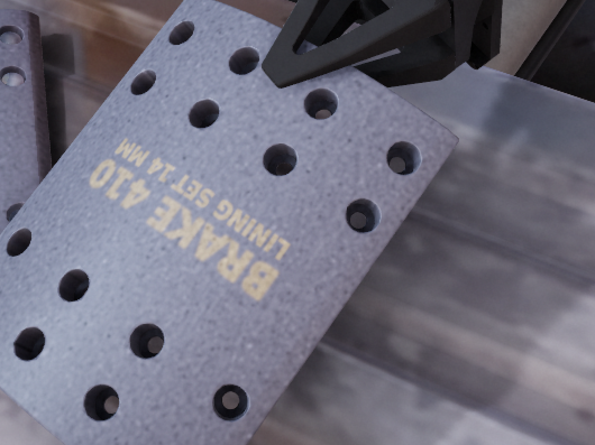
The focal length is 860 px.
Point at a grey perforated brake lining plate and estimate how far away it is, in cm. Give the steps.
Pixel: (212, 233)
Opposite edges: (51, 433), (334, 70)
Apparent size = √((334 − 51)² + (433 − 70)²) = 460 px
Real size ≈ 19.1 cm
Depth = focal length × real size / apparent size = 860 × 19.1 / 460 = 35.7 cm
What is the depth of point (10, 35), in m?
0.515
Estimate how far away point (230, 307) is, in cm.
35.1
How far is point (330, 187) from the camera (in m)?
0.360
